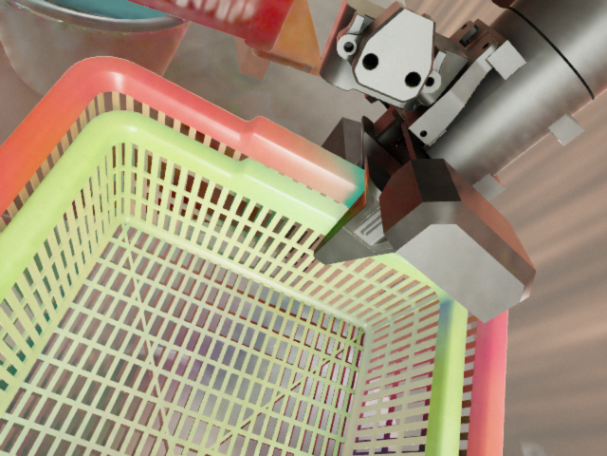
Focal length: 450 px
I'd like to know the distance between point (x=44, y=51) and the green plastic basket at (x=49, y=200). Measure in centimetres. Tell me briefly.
Straight line: 38.3 centimetres.
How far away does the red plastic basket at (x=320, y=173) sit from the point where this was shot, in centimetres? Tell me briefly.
Close to 24.9 centimetres.
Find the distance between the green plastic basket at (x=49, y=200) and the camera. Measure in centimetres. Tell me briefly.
20.2 centimetres, roughly.
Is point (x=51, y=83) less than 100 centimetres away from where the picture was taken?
yep
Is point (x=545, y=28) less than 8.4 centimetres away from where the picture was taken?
nope
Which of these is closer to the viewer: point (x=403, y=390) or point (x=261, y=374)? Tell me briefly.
Point (x=403, y=390) is closer.
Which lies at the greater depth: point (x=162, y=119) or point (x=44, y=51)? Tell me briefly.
Point (x=44, y=51) is further.
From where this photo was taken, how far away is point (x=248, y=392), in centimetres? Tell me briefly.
It's 27.7 centimetres away.
